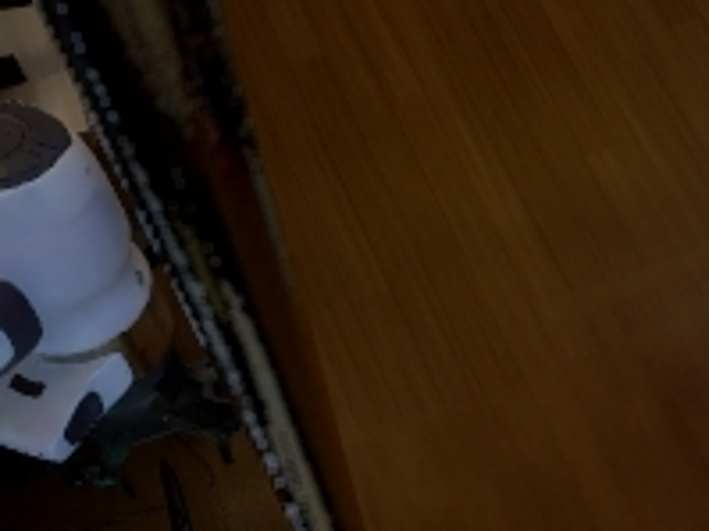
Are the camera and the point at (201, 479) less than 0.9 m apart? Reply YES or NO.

NO

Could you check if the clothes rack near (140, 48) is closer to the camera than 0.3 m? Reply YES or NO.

YES

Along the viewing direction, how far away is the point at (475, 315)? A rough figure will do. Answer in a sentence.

The depth is 1.7 m.

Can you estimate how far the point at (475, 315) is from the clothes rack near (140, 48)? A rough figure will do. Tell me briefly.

Roughly 1.5 m.

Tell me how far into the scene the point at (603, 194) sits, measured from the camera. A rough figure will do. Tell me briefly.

Approximately 1.7 m.

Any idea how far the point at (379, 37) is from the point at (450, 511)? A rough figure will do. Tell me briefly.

Around 0.7 m.

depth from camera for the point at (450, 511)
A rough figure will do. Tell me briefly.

Looks like 1.6 m.

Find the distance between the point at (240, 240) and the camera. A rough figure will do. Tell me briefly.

0.2 m, roughly.

